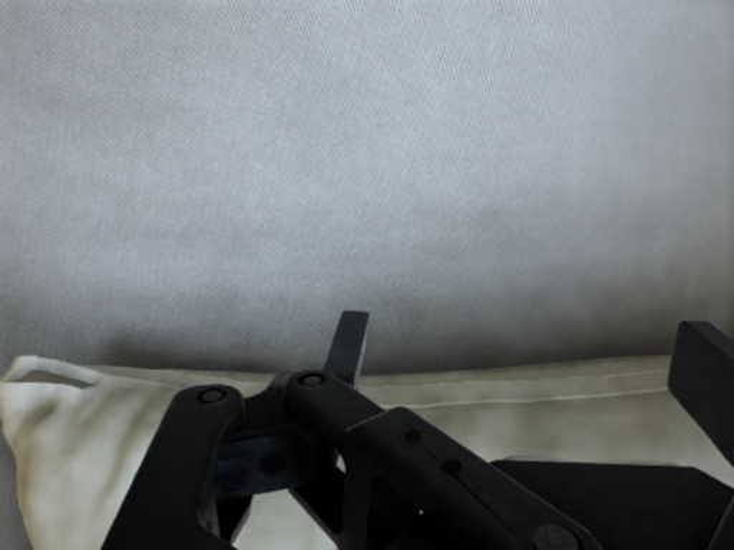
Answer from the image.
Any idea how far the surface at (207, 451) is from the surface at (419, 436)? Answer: 0.035 m
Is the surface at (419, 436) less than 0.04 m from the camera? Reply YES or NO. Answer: NO
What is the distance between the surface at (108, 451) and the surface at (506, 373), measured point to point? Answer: 0.167 m
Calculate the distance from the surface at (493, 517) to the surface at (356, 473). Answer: 0.028 m
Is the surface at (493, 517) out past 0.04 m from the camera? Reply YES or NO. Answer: YES
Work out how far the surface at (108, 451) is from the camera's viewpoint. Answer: 0.209 m
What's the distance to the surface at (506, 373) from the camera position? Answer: 0.258 m
